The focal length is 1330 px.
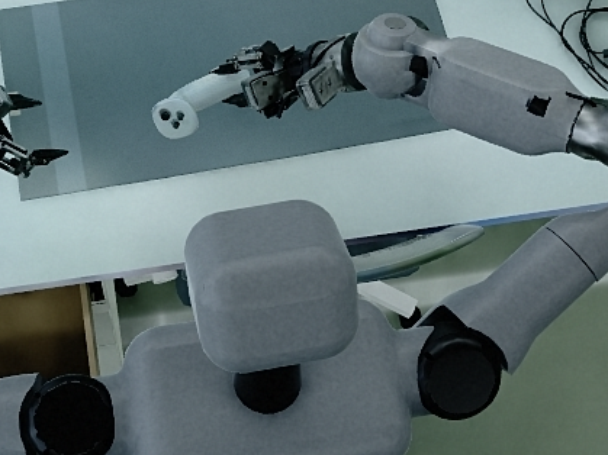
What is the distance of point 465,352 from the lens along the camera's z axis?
57.65 inches

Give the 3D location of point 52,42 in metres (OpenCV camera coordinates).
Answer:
(-0.406, -0.299, 2.149)

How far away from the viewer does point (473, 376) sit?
4.824 ft

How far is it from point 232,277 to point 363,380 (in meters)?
0.33

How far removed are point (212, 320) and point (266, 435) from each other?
272 mm

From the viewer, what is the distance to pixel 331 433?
1.42 meters

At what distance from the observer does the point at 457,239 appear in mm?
1884

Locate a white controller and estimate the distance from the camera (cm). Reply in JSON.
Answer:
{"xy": [173, 125], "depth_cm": 182.9}

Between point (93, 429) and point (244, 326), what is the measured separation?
32.2 cm

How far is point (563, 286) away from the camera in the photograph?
58.49 inches

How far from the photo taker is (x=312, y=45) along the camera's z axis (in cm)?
170.2

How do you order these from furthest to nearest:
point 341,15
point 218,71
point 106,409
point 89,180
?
point 341,15 → point 89,180 → point 218,71 → point 106,409

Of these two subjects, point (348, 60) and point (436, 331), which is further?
point (348, 60)

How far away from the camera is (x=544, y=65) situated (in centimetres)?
156.6

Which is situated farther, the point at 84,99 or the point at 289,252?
the point at 84,99

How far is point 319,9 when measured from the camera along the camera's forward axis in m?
2.21

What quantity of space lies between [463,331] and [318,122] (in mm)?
713

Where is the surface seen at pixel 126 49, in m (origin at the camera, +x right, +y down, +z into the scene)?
(-0.287, -0.288, 2.152)
